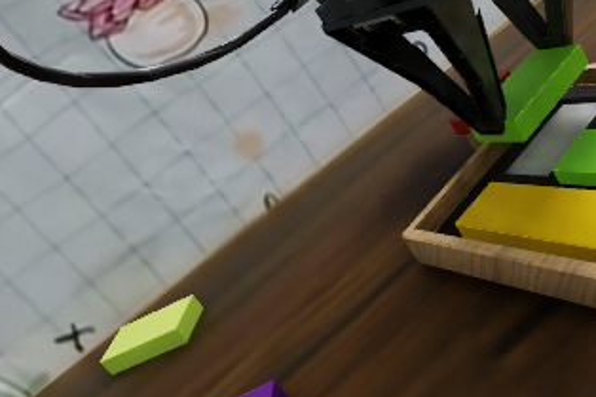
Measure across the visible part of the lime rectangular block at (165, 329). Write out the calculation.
True size ≈ 6.1 cm
Edge pixels: (100, 359), (201, 313)
Size in the image = √((201 − 100)² + (359 − 313)²) = 111 px
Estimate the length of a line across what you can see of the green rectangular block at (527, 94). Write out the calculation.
True size ≈ 5.8 cm
Edge pixels: (489, 142), (568, 45)
Size in the image = √((568 − 489)² + (142 − 45)²) = 125 px
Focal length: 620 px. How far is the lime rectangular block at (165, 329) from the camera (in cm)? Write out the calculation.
Depth = focal length × true size / size in the image = 620 × 6.1 / 111 = 34.1 cm
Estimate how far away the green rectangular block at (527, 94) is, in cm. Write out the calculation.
Depth = focal length × true size / size in the image = 620 × 5.8 / 125 = 28.8 cm
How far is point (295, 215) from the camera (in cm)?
39.5
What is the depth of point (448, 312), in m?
0.24
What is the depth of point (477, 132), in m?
0.27
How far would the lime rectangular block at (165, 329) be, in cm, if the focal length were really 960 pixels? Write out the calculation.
Depth = focal length × true size / size in the image = 960 × 6.1 / 111 = 52.8 cm
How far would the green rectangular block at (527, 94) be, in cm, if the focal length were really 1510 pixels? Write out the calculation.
Depth = focal length × true size / size in the image = 1510 × 5.8 / 125 = 70.1 cm
